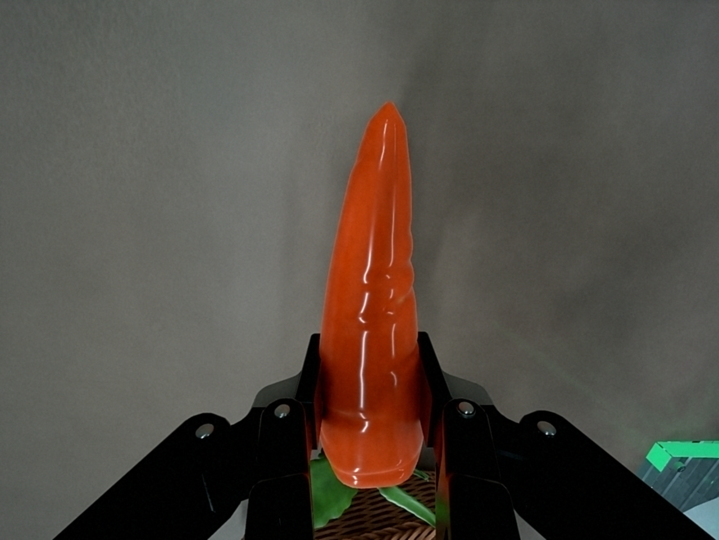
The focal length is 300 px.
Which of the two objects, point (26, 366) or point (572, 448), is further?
point (26, 366)

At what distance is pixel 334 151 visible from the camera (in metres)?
0.190

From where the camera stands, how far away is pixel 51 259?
201mm

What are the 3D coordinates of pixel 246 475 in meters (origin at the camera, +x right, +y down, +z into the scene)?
(-0.029, 0.053, 0.078)

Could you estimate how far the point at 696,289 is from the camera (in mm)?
249

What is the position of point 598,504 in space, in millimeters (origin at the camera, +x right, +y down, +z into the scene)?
(49, 48, 63)

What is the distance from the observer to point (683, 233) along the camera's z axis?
229 millimetres

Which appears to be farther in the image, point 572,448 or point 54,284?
point 54,284

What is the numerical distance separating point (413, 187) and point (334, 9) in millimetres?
105

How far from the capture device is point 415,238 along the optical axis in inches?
8.45

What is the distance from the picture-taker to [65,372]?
233 mm

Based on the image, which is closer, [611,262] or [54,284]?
[54,284]

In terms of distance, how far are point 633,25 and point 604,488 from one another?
0.245 m

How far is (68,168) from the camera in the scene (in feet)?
0.597

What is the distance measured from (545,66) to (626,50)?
0.050m

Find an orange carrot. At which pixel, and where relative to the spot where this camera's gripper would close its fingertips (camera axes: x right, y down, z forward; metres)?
[387, 397], offset (0.005, 0.007, -0.031)

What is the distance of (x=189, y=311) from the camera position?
222 mm

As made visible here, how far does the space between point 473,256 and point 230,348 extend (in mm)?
197
